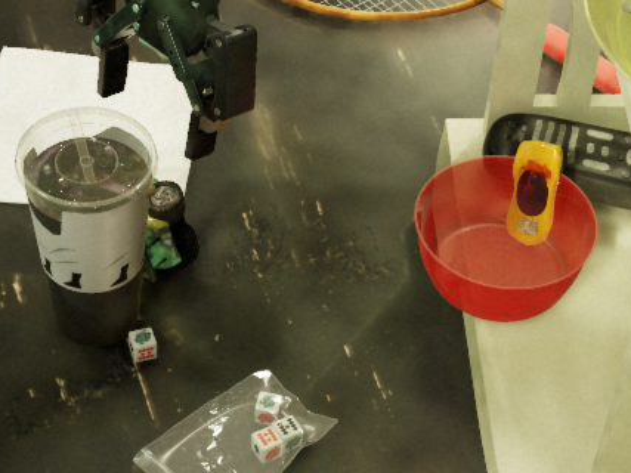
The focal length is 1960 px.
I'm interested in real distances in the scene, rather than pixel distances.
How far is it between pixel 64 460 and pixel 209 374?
0.390 feet

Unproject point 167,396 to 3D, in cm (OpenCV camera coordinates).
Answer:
(-9.9, 10.8, 131.8)

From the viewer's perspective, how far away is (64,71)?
60.13 inches

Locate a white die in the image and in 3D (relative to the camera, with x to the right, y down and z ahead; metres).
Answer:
(138, 346), at (-0.120, 0.074, 1.324)

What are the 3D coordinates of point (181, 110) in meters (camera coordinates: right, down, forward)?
(-0.103, -0.097, 1.505)

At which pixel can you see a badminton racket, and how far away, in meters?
(418, 15), 1.582 meters

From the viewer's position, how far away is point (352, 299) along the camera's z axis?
54.57 inches

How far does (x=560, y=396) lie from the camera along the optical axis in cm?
122.6

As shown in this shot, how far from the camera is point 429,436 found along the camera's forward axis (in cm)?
130.6

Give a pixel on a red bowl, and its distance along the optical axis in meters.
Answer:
[531,278], 1.291 meters

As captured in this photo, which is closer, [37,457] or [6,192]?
[37,457]

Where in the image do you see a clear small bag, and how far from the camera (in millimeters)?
[265, 436], 1275 millimeters

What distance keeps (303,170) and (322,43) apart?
0.14 meters

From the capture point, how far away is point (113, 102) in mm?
1507

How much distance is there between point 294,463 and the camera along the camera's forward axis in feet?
4.22

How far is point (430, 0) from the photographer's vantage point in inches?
63.53

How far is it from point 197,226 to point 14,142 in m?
0.16

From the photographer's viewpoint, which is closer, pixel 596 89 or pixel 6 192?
pixel 6 192

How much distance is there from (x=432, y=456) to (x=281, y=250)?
0.21 meters

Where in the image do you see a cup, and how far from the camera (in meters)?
(108,254), 1.266 meters

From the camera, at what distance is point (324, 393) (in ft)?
4.35

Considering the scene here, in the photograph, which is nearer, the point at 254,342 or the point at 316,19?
the point at 254,342
